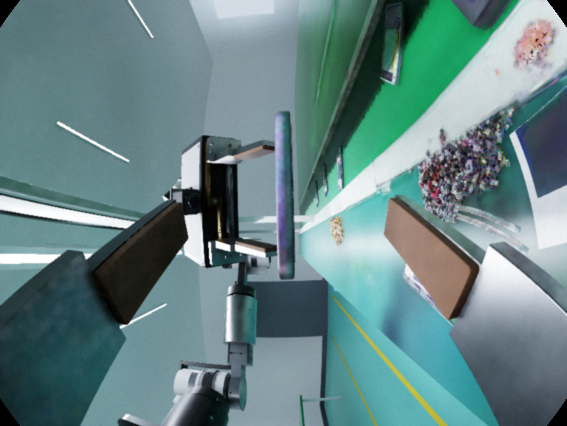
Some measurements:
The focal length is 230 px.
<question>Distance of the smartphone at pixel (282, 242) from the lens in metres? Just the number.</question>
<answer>0.099</answer>
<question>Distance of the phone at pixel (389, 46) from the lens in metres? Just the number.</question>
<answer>0.334</answer>
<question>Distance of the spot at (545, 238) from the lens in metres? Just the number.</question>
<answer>0.091</answer>
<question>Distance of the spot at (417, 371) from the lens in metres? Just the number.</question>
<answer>1.229</answer>
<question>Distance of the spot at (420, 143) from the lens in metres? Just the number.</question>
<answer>0.275</answer>
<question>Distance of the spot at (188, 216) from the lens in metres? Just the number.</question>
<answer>0.269</answer>
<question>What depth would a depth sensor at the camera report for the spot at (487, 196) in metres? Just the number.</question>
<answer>0.160</answer>
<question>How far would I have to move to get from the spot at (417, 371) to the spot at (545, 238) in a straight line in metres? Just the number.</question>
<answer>1.791</answer>
